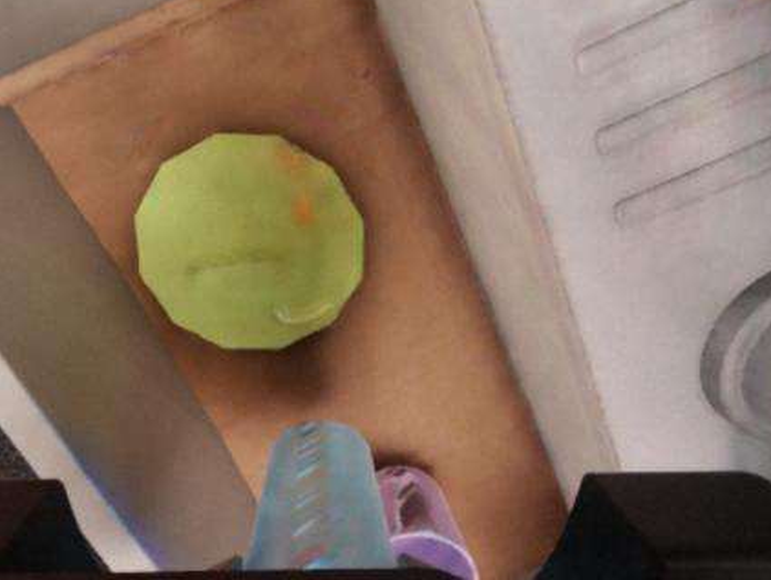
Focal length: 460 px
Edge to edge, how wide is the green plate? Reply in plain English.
The real-world width of the green plate is close to 9.4 centimetres.
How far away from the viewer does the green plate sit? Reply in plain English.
From where the picture was taken, the green plate is about 19.9 centimetres away.
